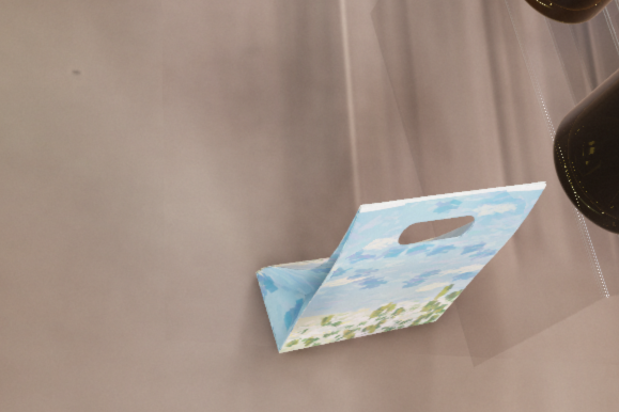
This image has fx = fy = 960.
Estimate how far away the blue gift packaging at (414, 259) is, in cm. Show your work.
Physical span: about 16.1 cm
Edge pixels: (260, 291), (507, 240)
Span in the image = sqrt((507 - 260)^2 + (291 - 240)^2) = 252 px
Depth = focal length * physical span / span in the image = 960 * 16.1 / 252 = 61.3 cm
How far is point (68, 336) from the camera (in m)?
0.56
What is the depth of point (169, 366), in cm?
58.1
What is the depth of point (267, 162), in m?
0.65
